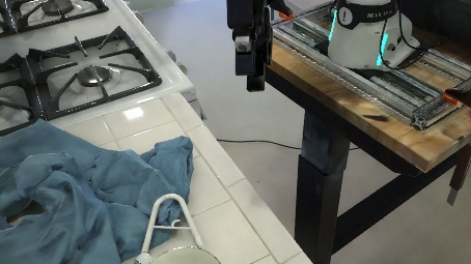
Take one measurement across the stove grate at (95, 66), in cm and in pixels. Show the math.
Actual span ≈ 22.7 cm
Edges: (35, 85), (142, 52)
Span in pixels = sqrt((142 - 35)^2 + (85 - 52)^2) = 112 px
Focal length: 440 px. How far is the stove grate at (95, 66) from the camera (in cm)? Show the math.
Distance = focal length * actual span / span in pixels = 440 * 22.7 / 112 = 89.2 cm
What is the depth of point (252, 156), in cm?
205.2
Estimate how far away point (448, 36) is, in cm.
102.3
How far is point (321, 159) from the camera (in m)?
1.093
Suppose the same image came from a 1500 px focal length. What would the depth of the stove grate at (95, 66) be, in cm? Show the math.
Distance = focal length * actual span / span in pixels = 1500 * 22.7 / 112 = 304.0 cm
